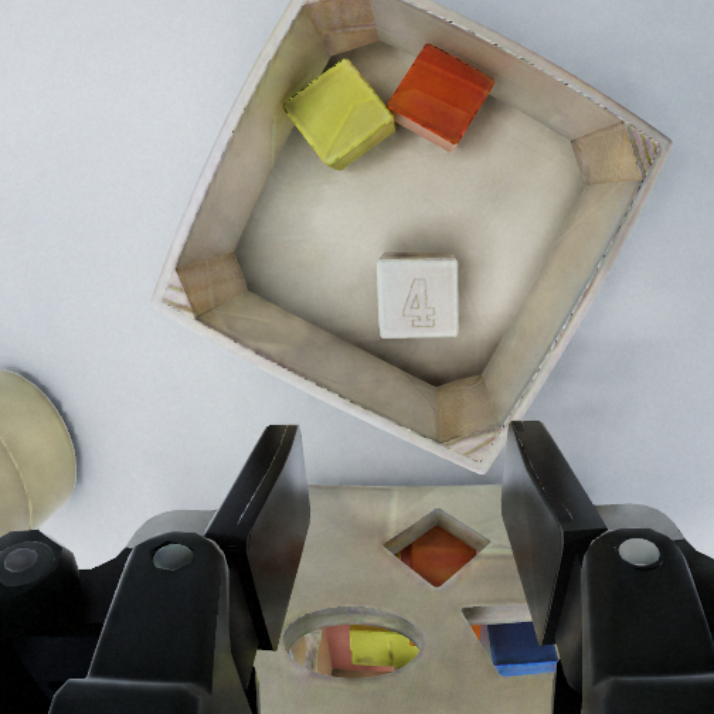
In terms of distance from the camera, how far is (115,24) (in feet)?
0.63

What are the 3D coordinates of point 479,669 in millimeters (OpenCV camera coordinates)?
(35, 96, 130)

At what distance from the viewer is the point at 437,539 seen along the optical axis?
213mm

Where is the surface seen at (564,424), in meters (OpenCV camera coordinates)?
(0.098, 0.033, 0.224)

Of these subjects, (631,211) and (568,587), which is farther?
(631,211)

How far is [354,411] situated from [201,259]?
8.0 centimetres

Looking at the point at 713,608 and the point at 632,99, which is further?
the point at 632,99

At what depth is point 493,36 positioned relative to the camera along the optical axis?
0.413 feet

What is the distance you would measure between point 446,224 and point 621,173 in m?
0.07

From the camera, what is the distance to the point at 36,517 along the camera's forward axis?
0.736ft

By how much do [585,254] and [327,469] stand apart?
0.16m

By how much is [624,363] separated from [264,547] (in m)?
0.20

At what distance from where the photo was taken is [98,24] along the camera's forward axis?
192mm

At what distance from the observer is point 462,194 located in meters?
0.20

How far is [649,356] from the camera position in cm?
20.9

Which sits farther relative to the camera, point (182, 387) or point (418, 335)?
point (182, 387)

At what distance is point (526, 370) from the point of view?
16.5cm
